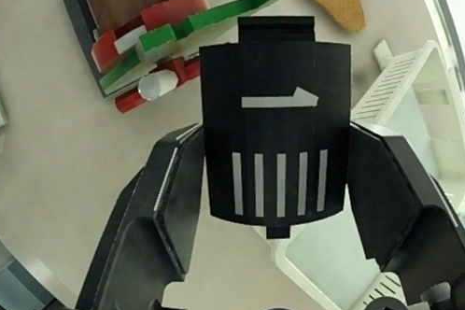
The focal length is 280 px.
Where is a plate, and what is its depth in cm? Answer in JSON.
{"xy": [286, 101], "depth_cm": 8.2}
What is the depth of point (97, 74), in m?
0.22
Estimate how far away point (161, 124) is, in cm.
26.5
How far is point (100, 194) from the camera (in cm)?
24.4
